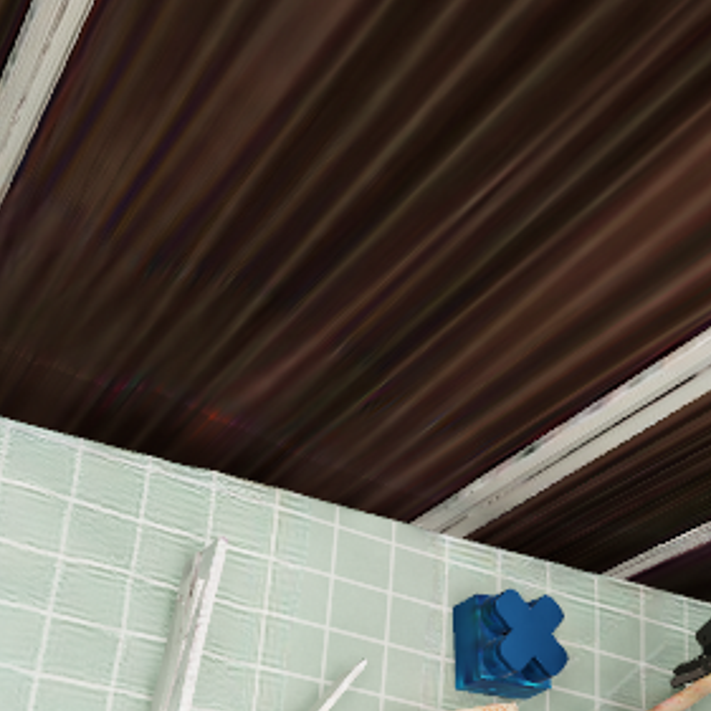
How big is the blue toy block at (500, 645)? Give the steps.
True span ≈ 7.9 cm
Endpoints: (452, 645), (561, 645)
Span in the image = 561 - 452 = 109 px
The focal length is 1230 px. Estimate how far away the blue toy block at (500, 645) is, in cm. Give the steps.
Distance = focal length * true span / span in the image = 1230 * 7.9 / 109 = 89.1 cm
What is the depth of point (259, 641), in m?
0.83
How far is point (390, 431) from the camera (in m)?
1.05
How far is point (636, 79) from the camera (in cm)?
70.9
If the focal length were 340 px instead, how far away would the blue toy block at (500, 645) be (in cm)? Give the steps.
Distance = focal length * true span / span in the image = 340 * 7.9 / 109 = 24.6 cm
